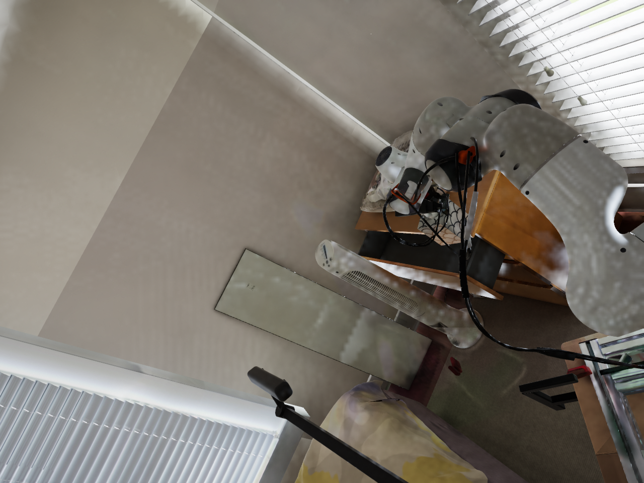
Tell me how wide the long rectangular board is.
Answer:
0.3m
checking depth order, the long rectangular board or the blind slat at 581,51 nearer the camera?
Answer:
the blind slat
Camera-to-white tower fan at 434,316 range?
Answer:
2.0m
